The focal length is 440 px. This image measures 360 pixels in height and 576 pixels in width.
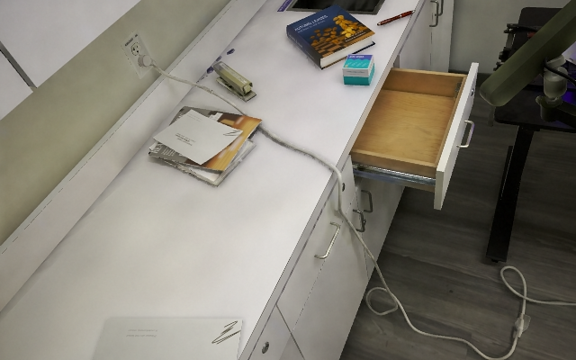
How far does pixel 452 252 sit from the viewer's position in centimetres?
181.0

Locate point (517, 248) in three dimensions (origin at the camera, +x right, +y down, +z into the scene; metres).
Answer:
(0.923, 0.276, 1.761)

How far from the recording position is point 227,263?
957 millimetres

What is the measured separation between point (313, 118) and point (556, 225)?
1234 millimetres

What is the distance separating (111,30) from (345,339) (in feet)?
4.001

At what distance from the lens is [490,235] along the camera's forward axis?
5.744 feet

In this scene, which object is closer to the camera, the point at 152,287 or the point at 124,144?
the point at 152,287

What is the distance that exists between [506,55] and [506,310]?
0.914 meters

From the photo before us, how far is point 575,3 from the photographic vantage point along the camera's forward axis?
52.8cm

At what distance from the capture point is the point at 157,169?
3.944ft

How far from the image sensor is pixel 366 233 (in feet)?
4.914

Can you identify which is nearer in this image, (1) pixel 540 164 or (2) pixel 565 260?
(2) pixel 565 260

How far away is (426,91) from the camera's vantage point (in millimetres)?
1397

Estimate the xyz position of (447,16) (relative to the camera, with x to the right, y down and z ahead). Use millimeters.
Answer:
(736, -753, 2023)

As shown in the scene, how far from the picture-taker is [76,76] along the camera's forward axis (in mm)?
1072

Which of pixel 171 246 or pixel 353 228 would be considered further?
pixel 353 228

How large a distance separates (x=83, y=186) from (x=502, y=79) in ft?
3.257
